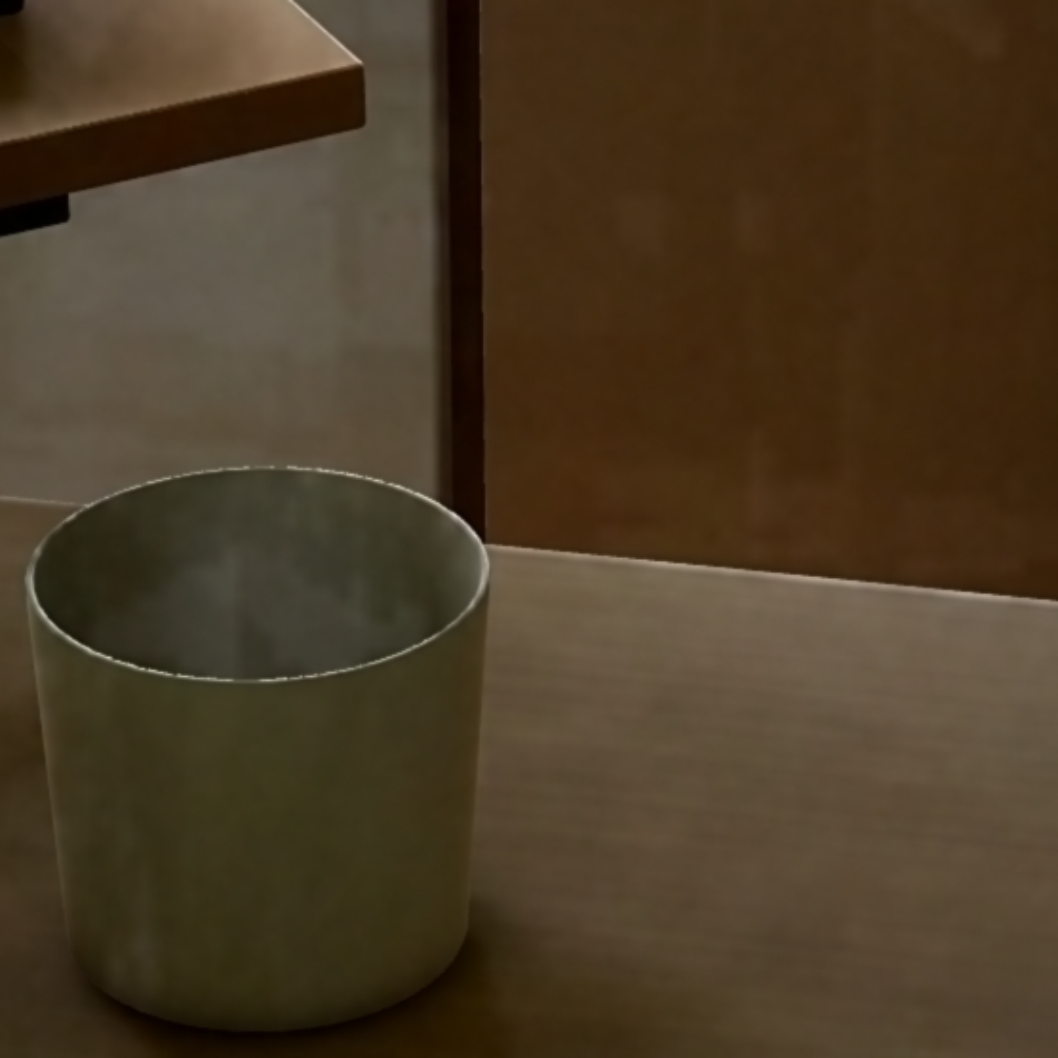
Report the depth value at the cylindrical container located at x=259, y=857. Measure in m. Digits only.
1.46
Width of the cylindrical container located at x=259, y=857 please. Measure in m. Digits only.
0.12
